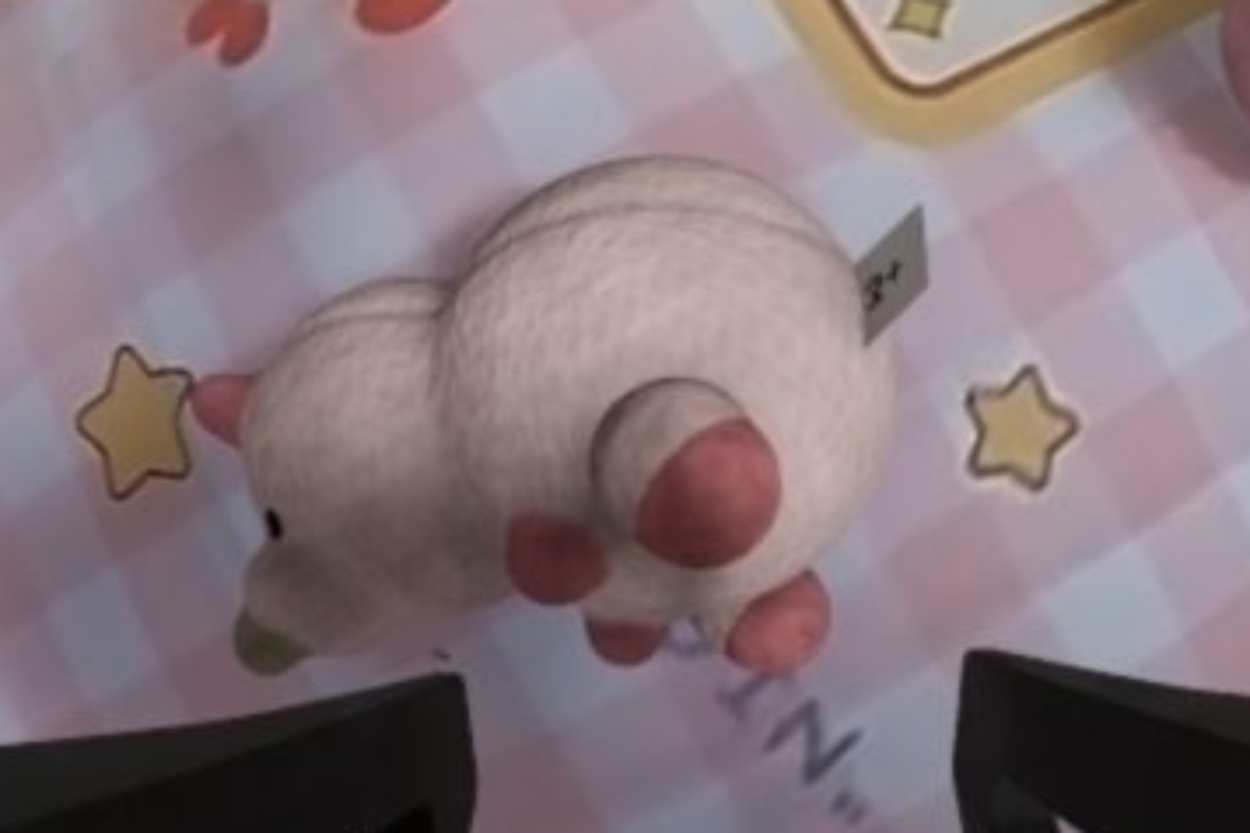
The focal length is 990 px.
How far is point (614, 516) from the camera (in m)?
0.124
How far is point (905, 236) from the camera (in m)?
0.142
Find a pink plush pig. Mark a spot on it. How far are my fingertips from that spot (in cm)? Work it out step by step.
Where the fingertips would meet: at (711, 727), depth ≈ 9.2 cm
Pink plush pig: at (688, 414), depth ≈ 12.2 cm
Ahead = object depth - fingertip depth = 12.2 - 9.2 = 3.0 cm
Right of the fingertips ≈ -0.4 cm
Down from the fingertips ≈ -2.9 cm
Distance = √(ahead² + right² + down²) = √(3.0² + (-0.4)² + (-2.9)²) = 4.2 cm
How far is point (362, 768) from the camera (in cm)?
6.4
